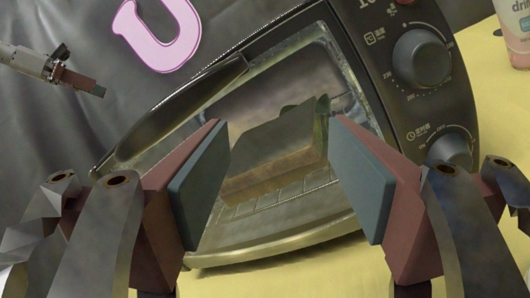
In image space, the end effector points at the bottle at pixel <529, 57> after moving up.
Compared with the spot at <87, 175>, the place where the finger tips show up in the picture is higher.
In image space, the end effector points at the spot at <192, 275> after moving down.
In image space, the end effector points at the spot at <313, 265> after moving down.
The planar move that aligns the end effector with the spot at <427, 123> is 10.1cm right and 0.1cm up.
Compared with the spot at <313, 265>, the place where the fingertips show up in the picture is higher.
